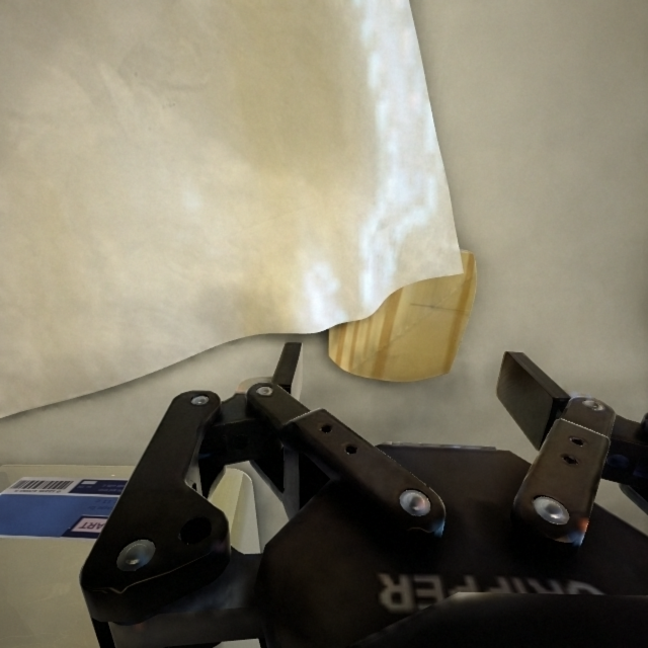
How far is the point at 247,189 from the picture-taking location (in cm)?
15.7

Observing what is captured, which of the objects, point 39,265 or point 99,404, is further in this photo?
point 99,404

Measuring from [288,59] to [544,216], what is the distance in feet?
0.40

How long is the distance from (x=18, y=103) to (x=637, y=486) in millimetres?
260

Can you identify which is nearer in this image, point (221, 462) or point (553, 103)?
point (221, 462)

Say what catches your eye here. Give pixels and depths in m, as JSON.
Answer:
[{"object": "wooden plaque", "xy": [429, 326], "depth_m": 0.170}]

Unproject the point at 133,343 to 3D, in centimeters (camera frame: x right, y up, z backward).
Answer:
(-9.2, -1.0, -17.6)

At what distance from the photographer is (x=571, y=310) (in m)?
0.17

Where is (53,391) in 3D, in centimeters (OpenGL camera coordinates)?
(-14.0, -3.5, -19.0)

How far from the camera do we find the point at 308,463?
94mm

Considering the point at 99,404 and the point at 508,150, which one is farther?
the point at 99,404

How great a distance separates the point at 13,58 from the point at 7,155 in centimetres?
3.7

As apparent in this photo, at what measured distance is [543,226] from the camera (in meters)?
0.16

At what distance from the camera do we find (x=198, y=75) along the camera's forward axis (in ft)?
0.47

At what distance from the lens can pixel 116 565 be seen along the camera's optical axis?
0.201 ft

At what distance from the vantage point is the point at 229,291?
167 millimetres

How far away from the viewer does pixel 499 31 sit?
13.7cm

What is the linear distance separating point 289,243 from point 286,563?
0.390 feet
